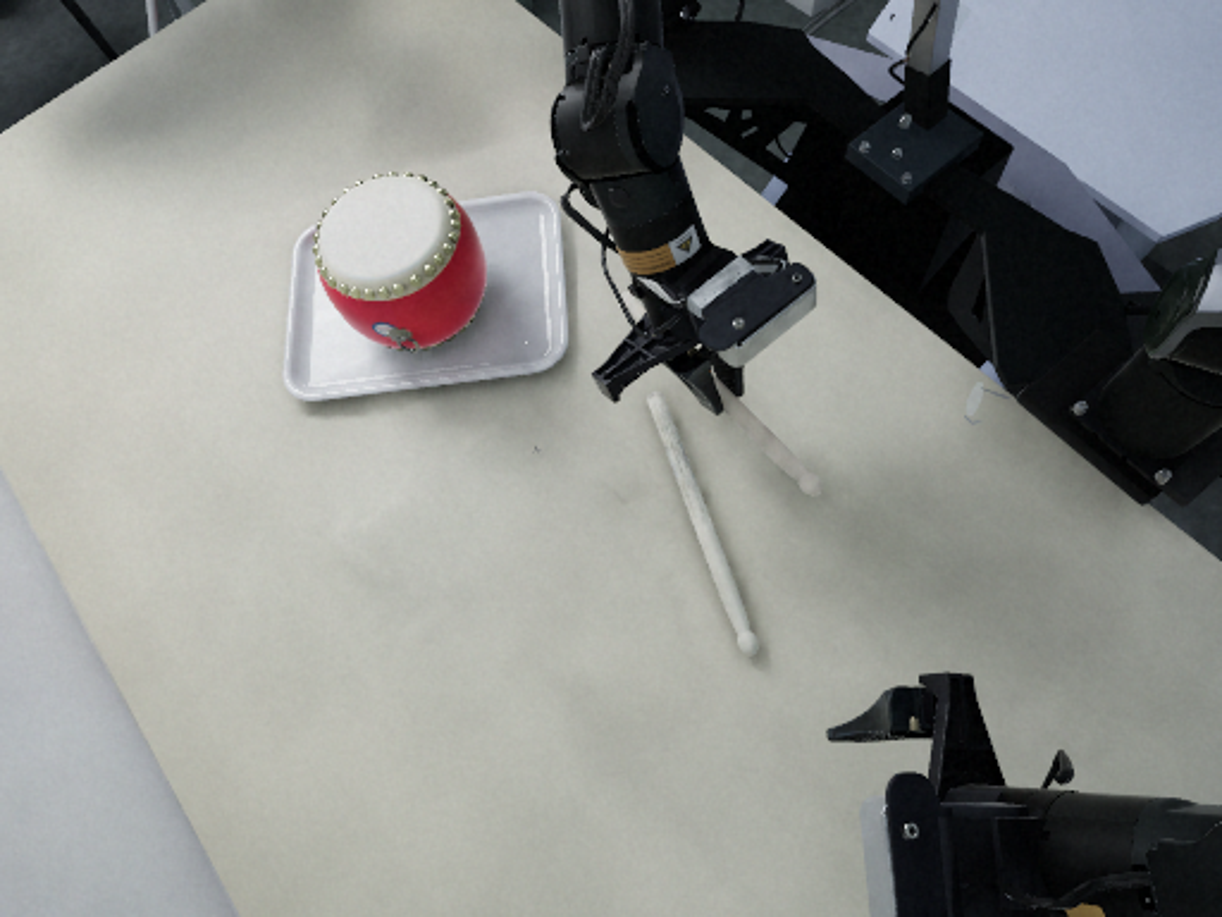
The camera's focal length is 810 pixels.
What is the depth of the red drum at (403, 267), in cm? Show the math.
True size ≈ 15.0 cm
Edge pixels: (360, 180), (443, 345)
Size in the image = √((443 − 360)² + (345 − 180)²) = 185 px
Depth = focal length × true size ÷ size in the image = 810 × 15.0 ÷ 185 = 65.7 cm
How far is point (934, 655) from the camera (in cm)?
59.1
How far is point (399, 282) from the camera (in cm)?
63.9
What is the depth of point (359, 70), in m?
0.88
